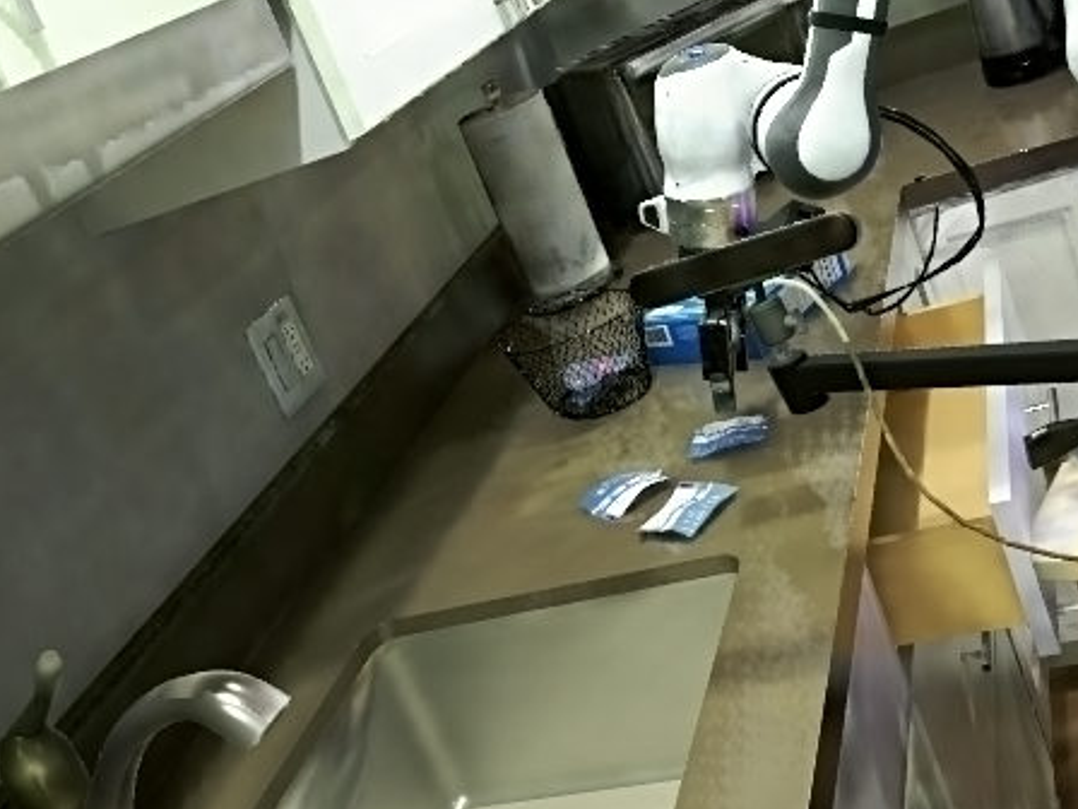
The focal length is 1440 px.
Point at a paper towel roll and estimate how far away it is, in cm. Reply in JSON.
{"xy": [520, 176], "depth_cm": 207.8}
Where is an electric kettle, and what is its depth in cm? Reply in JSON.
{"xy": [1026, 15], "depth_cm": 227.3}
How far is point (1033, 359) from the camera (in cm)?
96.4
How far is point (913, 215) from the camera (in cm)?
209.2
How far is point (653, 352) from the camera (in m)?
1.750
